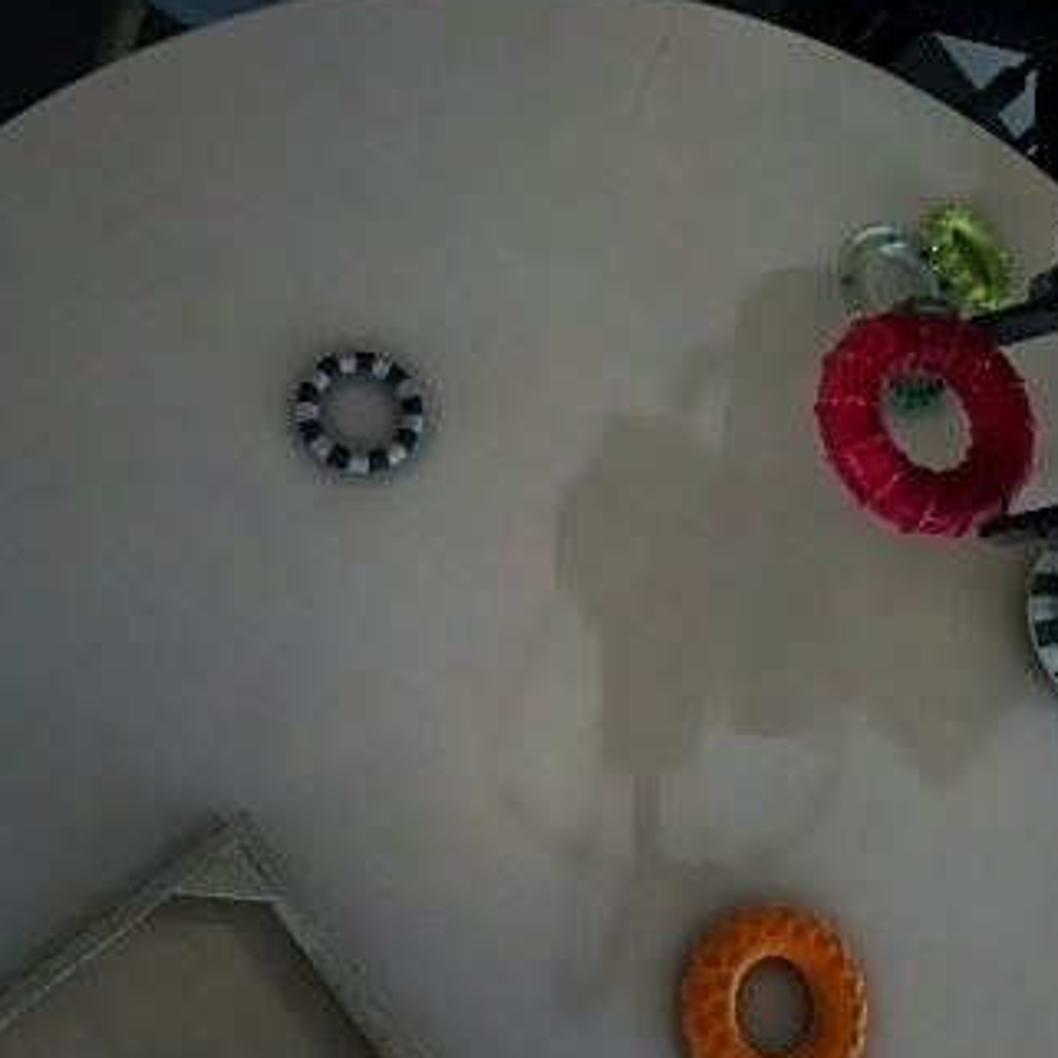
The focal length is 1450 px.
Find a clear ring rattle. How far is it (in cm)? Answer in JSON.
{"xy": [852, 301], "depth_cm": 79.1}
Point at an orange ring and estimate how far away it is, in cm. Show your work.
Position in the image: (766, 931)
Endpoints: (682, 997), (863, 997)
Size in pixels = 863 − 682 = 181 px
Actual size ≈ 8.6 cm
Depth = focal length × actual size / size in pixels = 1450 × 8.6 / 181 = 68.9 cm
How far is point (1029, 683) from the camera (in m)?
0.774
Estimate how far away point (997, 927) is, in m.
0.724
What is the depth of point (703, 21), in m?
0.842
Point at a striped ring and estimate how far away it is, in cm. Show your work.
Position in the image: (410, 413)
Endpoints: (297, 410), (421, 410)
Size in pixels = 421 − 297 = 124 px
Actual size ≈ 5.9 cm
Depth = focal length × actual size / size in pixels = 1450 × 5.9 / 124 = 69.0 cm
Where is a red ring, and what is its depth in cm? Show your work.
Position in the image: (921, 347)
Endpoints: (831, 353), (1020, 490)
Size in pixels = √((1020 − 831)² + (490 − 353)²) = 233 px
Actual size ≈ 9.1 cm
Depth = focal length × actual size / size in pixels = 1450 × 9.1 / 233 = 56.6 cm
